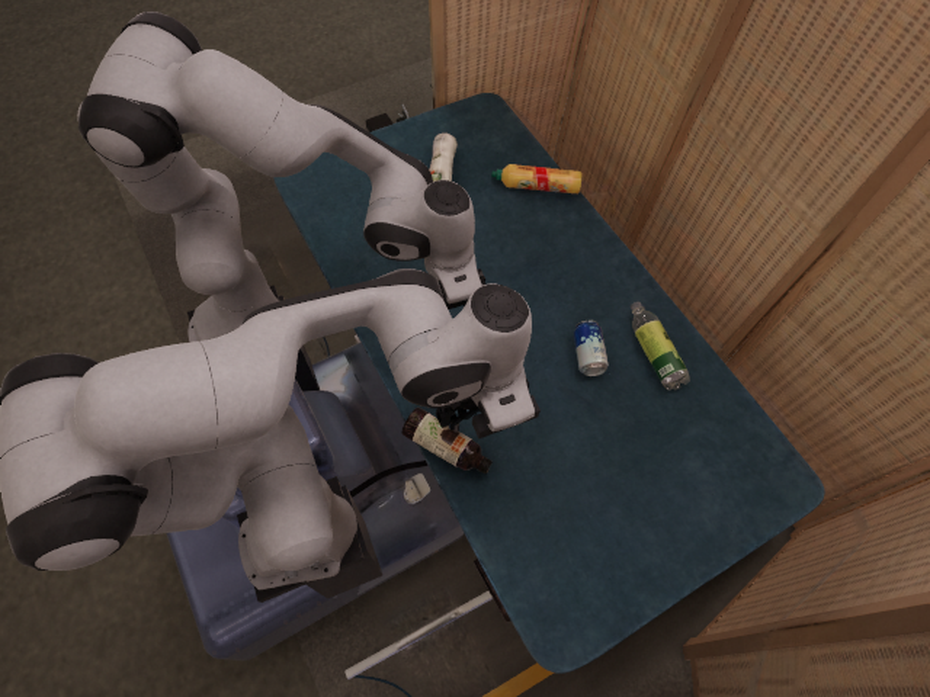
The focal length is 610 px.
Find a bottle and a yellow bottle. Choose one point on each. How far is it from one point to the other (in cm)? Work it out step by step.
Bottle: pixel (654, 341), depth ≈ 136.9 cm
Yellow bottle: pixel (522, 180), depth ≈ 160.3 cm
Difference across the image ≈ 50.8 cm
Depth difference = 160.3 − 136.9 = 23.4 cm
Straight-line distance = √(difference across the image² + depth difference²) = √(50.8² + 23.4²) = 55.9 cm
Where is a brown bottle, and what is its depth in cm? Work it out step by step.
Position in the image: (443, 437)
Edges: (407, 418), (480, 462)
Apparent span = √((480 − 407)² + (462 − 418)²) = 85 px
Real span ≈ 17.6 cm
Distance = focal length × real span ÷ apparent span = 610 × 17.6 ÷ 85 = 126.3 cm
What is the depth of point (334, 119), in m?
0.91
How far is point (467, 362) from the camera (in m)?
0.71
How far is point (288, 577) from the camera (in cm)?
110.9
